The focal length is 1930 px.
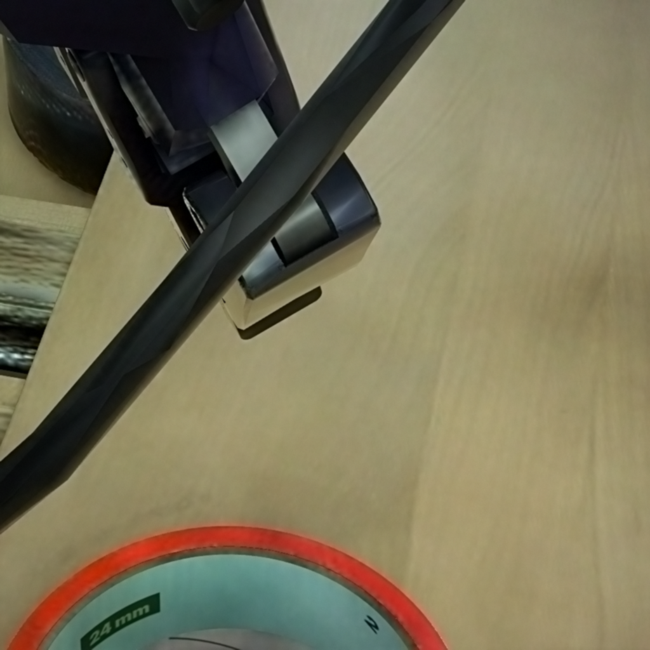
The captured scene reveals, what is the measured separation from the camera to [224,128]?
32.6 cm

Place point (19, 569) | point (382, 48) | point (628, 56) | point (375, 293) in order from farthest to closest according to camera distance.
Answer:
point (628, 56) → point (375, 293) → point (19, 569) → point (382, 48)

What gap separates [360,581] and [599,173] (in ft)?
0.739

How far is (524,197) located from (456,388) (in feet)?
0.260

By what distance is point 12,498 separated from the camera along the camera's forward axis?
173mm

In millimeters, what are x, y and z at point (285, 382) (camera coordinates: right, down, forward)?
(-10, 15, 514)

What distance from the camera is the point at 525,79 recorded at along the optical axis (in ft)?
1.986

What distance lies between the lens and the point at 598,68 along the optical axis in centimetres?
61.1

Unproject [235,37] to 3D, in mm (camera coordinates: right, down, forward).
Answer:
(-15, -48, 319)

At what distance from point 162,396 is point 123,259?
0.052 metres

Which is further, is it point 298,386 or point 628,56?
point 628,56

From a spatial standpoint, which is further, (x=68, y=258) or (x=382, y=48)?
(x=68, y=258)

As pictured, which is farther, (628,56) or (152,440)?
(628,56)

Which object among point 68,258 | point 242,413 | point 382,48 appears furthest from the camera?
point 68,258

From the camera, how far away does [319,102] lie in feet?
0.547

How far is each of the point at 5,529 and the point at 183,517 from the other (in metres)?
0.303

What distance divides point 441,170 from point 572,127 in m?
0.047

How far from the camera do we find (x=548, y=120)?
1.944 feet

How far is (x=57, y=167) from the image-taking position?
2.563 feet

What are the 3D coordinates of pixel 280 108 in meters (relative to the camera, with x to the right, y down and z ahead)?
(-0.008, -0.041, 0.367)

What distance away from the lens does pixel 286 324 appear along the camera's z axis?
20.80 inches

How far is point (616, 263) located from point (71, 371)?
15.8cm

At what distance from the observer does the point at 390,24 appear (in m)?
0.170
